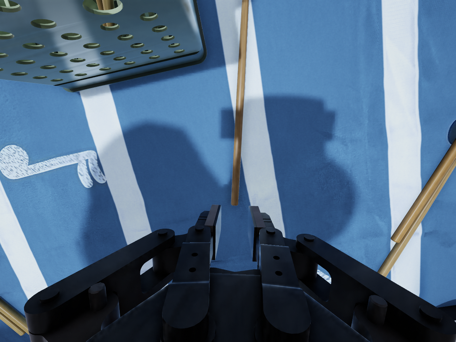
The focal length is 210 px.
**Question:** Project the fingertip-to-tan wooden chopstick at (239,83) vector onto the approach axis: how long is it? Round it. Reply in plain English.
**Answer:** Approximately 5 cm.

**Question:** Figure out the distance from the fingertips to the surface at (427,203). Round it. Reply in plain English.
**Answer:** About 19 cm.

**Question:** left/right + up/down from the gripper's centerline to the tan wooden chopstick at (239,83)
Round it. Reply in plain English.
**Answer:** The offset is 0 cm right and 10 cm up.

